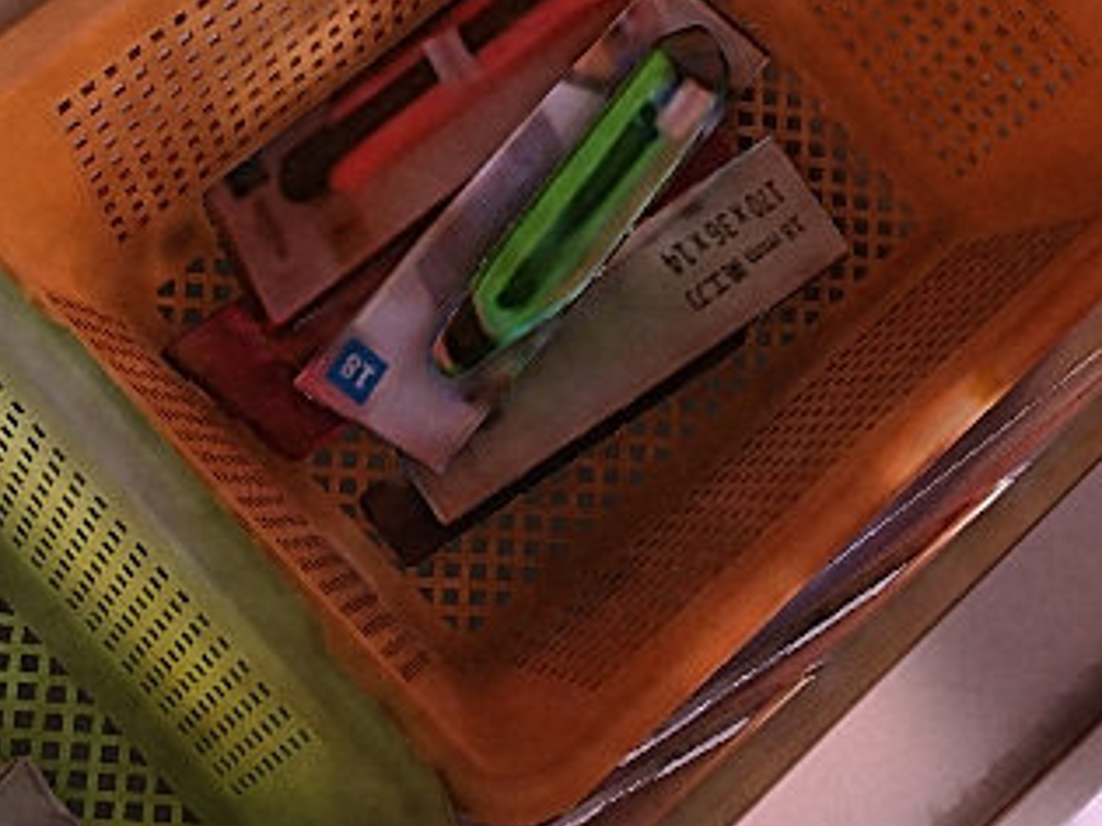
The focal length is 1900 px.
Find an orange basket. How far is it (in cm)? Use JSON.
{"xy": [732, 547], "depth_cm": 63.8}
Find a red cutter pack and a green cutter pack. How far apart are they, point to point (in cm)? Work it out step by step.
Red cutter pack: at (411, 162), depth ~ 69.8 cm
Green cutter pack: at (425, 309), depth ~ 69.2 cm
Gap across the image ~ 5.6 cm
Depth gap = 69.8 - 69.2 = 0.6 cm
Distance = sqrt(gap across the image**2 + depth gap**2) = sqrt(5.6**2 + 0.6**2) = 5.6 cm
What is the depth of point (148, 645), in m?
0.628
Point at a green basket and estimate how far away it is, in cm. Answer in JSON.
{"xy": [215, 708], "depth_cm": 62.3}
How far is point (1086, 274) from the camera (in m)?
0.648
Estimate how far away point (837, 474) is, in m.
0.629
